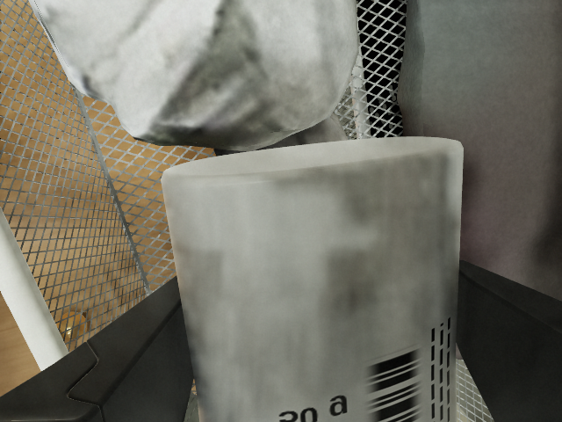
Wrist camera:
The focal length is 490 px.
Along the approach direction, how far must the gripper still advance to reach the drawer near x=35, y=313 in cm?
approx. 5.8cm
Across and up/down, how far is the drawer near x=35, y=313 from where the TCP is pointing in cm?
left 9.5cm; down 4.3cm
